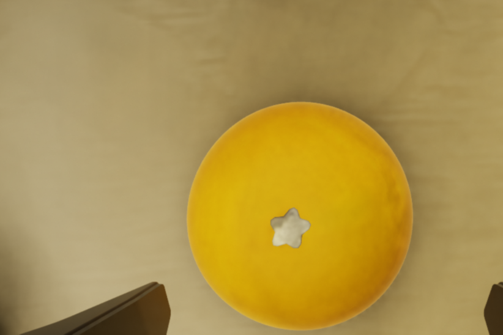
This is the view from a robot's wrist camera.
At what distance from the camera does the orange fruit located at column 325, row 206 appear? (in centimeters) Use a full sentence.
The z-distance from the camera to the orange fruit located at column 325, row 206 is 15.5 cm.
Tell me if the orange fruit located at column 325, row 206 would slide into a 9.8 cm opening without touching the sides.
yes
